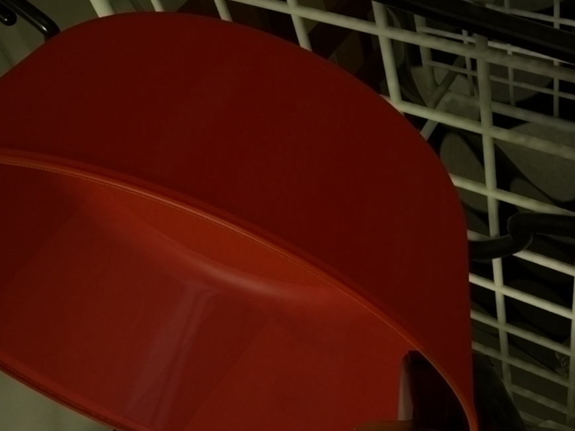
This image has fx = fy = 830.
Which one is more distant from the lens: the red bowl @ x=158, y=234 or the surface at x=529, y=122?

the surface at x=529, y=122

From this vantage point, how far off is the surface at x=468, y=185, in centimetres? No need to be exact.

24 centimetres

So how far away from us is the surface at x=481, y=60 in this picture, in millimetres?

196 millimetres

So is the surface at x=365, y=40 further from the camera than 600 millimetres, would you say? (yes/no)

yes

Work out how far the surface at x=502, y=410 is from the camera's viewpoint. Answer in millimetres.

137 millimetres

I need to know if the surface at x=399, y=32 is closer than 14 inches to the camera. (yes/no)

yes

